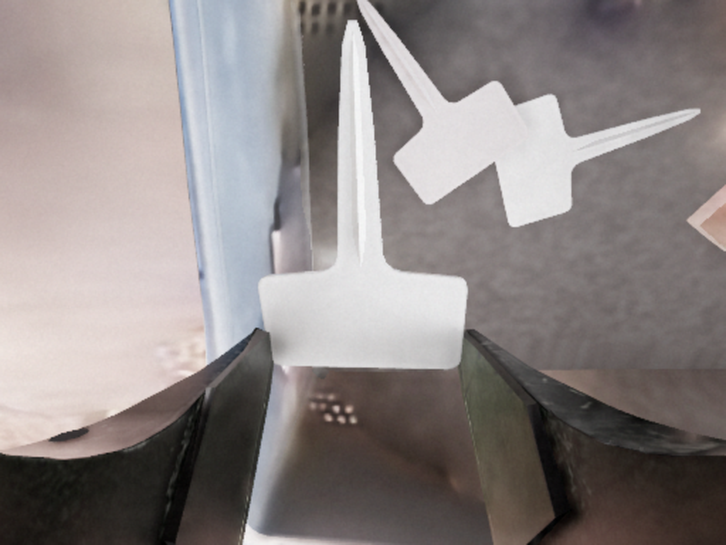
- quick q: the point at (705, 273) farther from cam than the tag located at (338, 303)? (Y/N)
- Y
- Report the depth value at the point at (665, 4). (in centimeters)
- 19.8 centimeters
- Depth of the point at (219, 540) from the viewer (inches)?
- 3.8 inches
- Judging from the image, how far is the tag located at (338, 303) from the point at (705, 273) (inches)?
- 9.4 inches
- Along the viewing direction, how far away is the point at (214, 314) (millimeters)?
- 185 millimeters
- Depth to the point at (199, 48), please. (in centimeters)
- 15.2 centimeters
